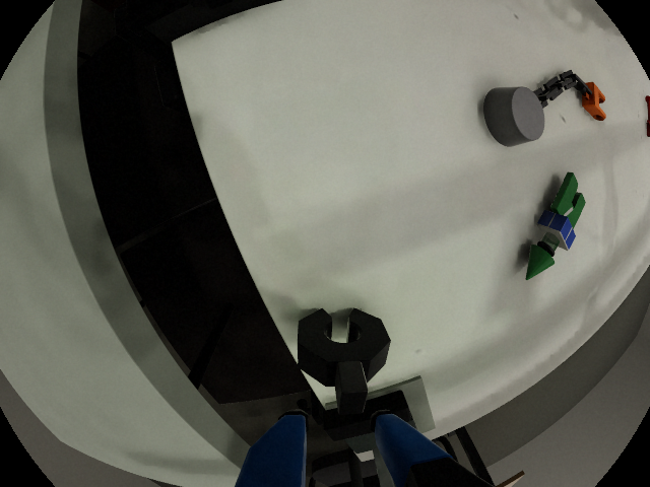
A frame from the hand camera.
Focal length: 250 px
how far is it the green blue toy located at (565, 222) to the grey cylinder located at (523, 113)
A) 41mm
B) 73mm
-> B
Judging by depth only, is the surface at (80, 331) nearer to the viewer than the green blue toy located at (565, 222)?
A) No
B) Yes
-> A
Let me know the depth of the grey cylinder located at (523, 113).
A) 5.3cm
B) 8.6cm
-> B
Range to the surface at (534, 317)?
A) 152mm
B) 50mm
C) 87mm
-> A
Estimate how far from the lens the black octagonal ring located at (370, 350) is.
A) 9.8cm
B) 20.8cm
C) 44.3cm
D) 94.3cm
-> A
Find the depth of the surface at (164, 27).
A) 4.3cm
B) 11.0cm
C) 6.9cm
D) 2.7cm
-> C
